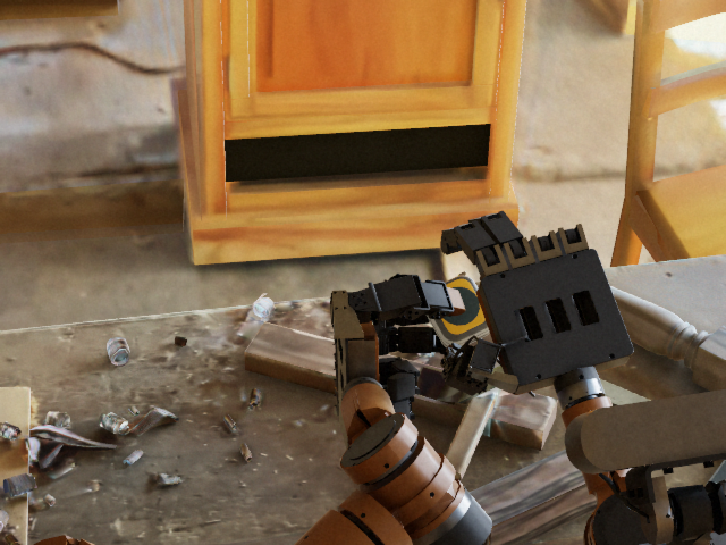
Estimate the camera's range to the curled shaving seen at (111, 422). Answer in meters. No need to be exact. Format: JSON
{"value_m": 2.3}

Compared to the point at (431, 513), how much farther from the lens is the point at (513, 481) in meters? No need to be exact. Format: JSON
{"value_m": 0.4}

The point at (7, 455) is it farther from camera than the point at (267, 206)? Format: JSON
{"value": false}

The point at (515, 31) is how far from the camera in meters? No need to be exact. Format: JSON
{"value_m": 3.4}

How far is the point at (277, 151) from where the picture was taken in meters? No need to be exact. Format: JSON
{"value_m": 3.5}

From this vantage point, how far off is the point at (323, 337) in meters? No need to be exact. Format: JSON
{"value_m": 2.4}

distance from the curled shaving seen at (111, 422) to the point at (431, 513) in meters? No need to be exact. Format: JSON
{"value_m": 0.6}

